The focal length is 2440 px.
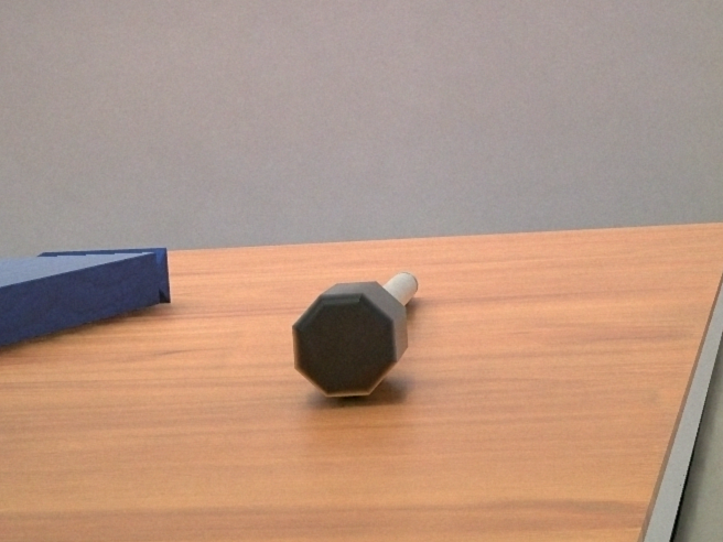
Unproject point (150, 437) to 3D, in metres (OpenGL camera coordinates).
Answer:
(-0.031, -0.025, -0.358)

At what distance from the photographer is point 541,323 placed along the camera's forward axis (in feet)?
1.571

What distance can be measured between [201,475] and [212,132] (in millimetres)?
475

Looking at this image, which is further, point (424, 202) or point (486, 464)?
point (424, 202)

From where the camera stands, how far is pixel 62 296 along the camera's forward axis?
517 mm

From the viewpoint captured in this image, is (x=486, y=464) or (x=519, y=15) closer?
(x=486, y=464)

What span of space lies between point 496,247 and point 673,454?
0.349 meters

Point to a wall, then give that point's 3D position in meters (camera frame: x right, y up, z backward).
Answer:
(120, 279), at (-0.054, -0.002, -0.544)

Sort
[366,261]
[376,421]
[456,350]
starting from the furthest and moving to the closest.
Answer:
1. [366,261]
2. [456,350]
3. [376,421]

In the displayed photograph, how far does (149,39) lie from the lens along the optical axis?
2.596ft

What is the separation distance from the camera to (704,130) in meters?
0.763

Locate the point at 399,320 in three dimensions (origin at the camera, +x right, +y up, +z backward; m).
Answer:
(0.006, -0.008, -0.389)

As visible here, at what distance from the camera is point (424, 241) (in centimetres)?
72.1

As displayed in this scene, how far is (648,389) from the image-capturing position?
37.6 cm

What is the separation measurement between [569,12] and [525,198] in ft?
0.198

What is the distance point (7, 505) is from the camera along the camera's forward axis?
0.308 m

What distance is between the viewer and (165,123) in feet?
2.601

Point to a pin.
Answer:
(349, 321)

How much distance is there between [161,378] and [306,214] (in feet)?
1.183
